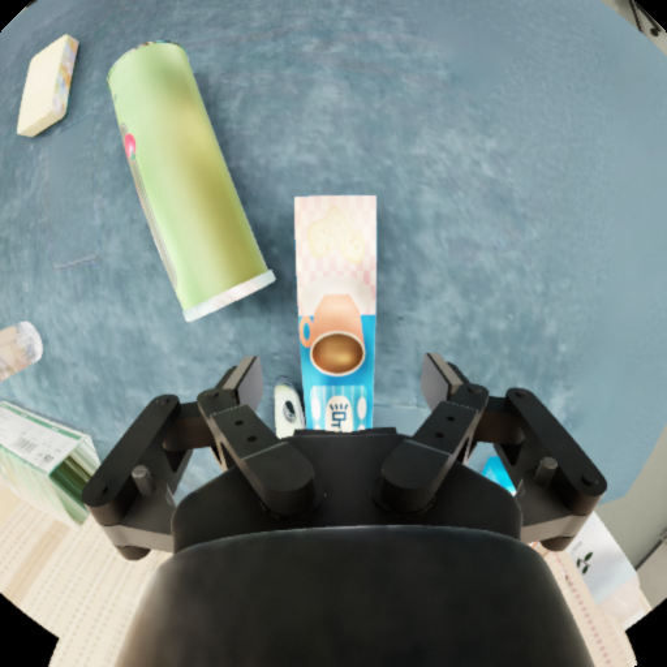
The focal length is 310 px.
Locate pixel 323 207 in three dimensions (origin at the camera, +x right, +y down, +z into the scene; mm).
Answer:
(-6, -79, 183)

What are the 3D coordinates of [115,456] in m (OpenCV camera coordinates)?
(-0.063, 0.036, 0.069)

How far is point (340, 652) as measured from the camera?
0.015 metres

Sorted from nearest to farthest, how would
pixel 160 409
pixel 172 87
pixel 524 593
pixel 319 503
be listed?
1. pixel 524 593
2. pixel 319 503
3. pixel 160 409
4. pixel 172 87

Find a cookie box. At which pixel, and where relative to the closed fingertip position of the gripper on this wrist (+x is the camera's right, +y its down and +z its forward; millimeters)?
(338, 298), offset (-1, -41, 46)

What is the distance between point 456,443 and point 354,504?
0.030 m

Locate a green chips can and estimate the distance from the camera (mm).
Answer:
[196, 202], 164 mm

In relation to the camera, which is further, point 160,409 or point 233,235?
point 233,235

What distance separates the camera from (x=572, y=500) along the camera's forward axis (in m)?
0.053

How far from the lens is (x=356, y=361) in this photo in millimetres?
215

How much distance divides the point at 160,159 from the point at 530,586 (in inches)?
9.02

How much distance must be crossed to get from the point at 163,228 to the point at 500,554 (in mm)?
210

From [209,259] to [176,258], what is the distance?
23 millimetres

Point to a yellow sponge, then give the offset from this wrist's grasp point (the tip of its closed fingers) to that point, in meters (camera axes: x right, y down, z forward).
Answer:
(56, 117), offset (-0.298, -0.247, 0.018)

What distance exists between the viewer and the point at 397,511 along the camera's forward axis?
5.7cm

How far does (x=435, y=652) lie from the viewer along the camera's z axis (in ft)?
0.047

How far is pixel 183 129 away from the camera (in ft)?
0.500

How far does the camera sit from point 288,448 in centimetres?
6.8

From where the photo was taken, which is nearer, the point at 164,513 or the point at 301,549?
the point at 301,549

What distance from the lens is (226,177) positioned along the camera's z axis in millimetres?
181
